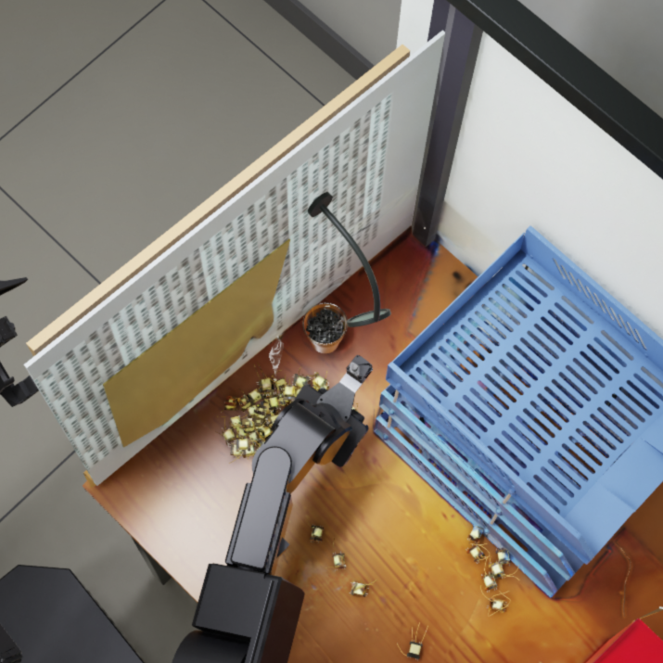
**What's the length of the vector from the round magnifying glass at pixel (x=374, y=314) to the clear plastic cup at pixel (x=325, y=350)? Use meters.**
0.22

**Which has the larger depth value, the point at (x=274, y=21) or the brown sheet at pixel (x=156, y=371)?**
point at (x=274, y=21)

**Please tell me the depth of the point at (x=215, y=636) as seen from the camera. Use meters.**
1.69

**For this image, determine the depth of the round magnifying glass at pixel (x=374, y=314). Use meters.**
1.80

**The point at (x=190, y=394) to the brown sheet at pixel (x=156, y=371), how far? Use meters.**
0.18

**At what distance from the camera does the clear plastic cup at pixel (x=325, y=350) appear? Use meters.**
2.01

**Tell me the distance from the viewpoint to the point at (x=180, y=139). Use meters.**
2.97

